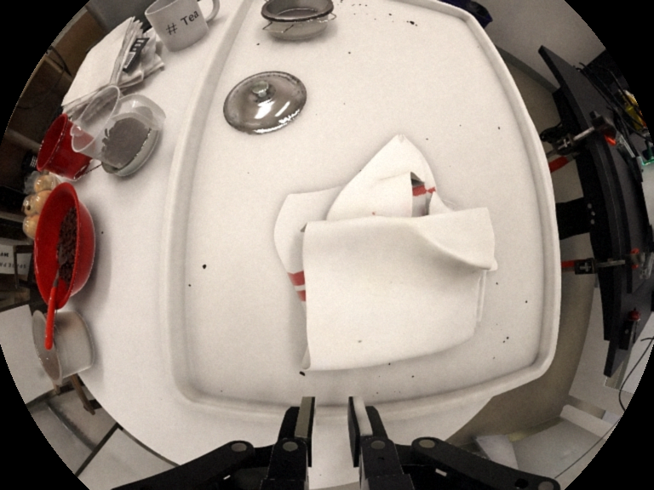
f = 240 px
Operator: Estimate how far from the lens the clear cup near (114,119) is. (in millimeters) Leave out the unit.
Robot: 139
Operator: How much distance separates the camera from the pot lid near (259,108), in millimeters? Leave out the unit.
Robot: 208
Operator: Quick one: depth of the red bowl near (67,196), in millimeters? Leave out the unit.
Robot: 174
Operator: Say the depth of the white towel near (411,254). (in millimeters) Leave out the unit.
Robot: 150
